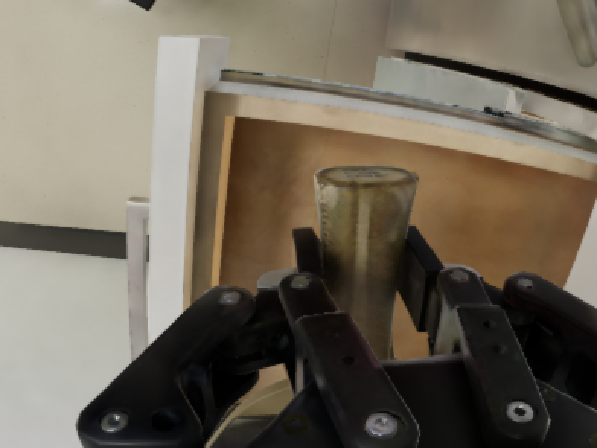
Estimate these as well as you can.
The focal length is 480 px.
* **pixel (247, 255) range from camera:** 14.8 inches
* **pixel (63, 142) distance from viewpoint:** 40.0 inches
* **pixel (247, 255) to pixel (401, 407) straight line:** 12.1 inches
